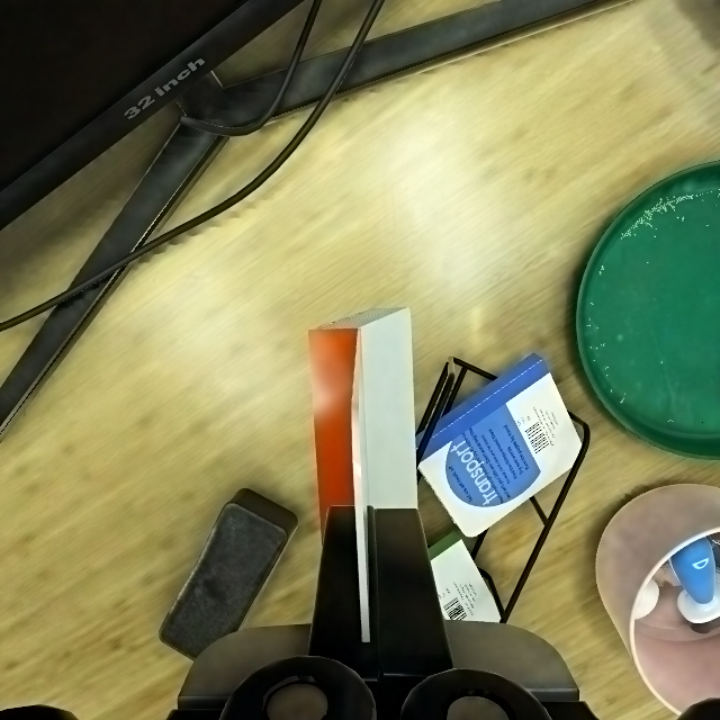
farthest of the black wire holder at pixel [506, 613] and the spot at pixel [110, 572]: the spot at pixel [110, 572]
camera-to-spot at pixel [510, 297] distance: 14.8 in
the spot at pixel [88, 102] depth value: 11.2 in
